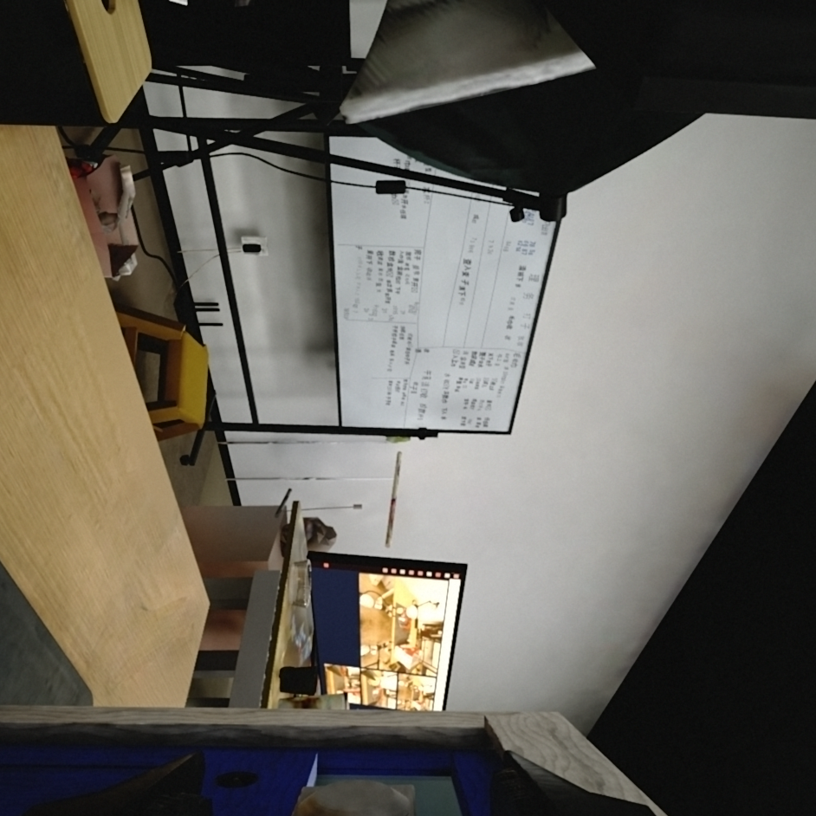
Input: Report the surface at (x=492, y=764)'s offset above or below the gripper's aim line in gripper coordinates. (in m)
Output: 0.055 m down
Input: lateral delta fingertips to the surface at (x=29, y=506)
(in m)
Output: 0.239 m left
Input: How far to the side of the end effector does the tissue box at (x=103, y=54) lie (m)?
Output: 0.152 m left
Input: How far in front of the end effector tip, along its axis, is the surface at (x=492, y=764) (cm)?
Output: around 13.5 cm
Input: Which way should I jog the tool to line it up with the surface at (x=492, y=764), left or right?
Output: right
